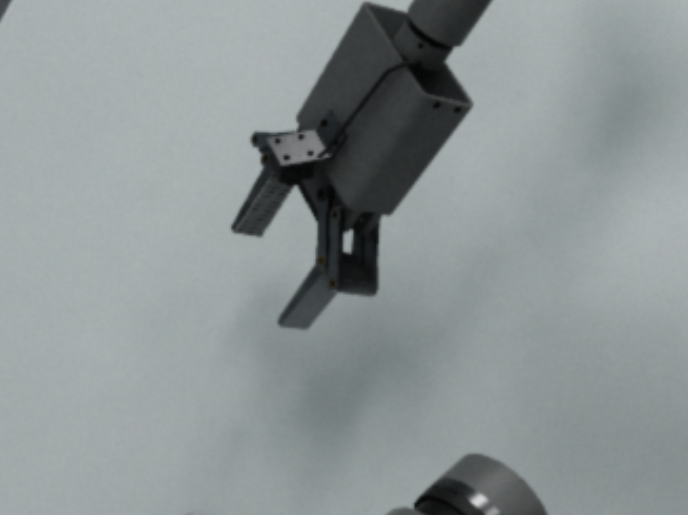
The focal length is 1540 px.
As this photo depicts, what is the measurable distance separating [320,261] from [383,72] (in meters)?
0.131

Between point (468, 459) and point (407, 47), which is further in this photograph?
point (407, 47)

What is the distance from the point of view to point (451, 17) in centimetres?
92.2

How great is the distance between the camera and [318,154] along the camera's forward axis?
0.971m

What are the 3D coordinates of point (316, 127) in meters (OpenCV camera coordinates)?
(-0.018, -0.084, 0.997)

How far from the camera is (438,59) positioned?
0.946m

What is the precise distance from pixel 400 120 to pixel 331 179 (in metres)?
0.072

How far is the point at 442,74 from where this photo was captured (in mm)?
953

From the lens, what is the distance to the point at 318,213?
3.251 ft

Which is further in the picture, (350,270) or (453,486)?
(350,270)

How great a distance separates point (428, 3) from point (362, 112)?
80 millimetres

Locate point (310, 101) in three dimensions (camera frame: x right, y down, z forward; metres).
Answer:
(-0.022, -0.102, 1.005)

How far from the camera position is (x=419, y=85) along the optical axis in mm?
924

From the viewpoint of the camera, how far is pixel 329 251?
3.220 feet

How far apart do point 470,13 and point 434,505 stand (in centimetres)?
43.1

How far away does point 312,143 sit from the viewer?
98.0 centimetres

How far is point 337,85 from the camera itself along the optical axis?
3.226 feet

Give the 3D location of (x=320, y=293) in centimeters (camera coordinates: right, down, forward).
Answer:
(-1.5, 2.3, 100.4)

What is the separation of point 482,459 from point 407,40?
42.1cm

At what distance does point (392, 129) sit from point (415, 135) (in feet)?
0.049

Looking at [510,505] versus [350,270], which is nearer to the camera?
[510,505]
